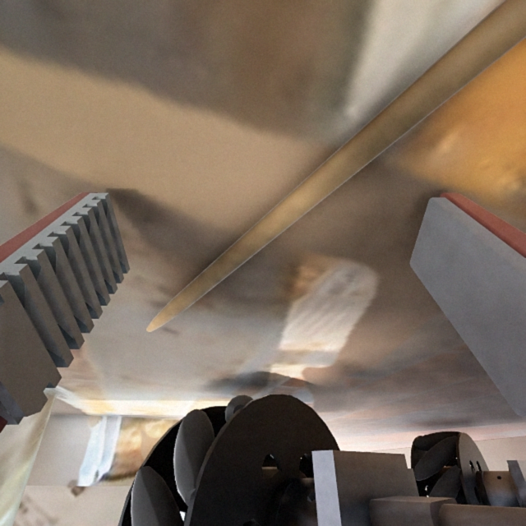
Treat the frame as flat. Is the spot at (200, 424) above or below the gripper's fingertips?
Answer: below
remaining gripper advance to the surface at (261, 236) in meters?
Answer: about 0.007 m
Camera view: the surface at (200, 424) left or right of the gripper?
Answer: left
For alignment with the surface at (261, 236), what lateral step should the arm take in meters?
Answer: left: 0.002 m
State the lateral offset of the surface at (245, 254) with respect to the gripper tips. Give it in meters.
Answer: left: 0.007 m
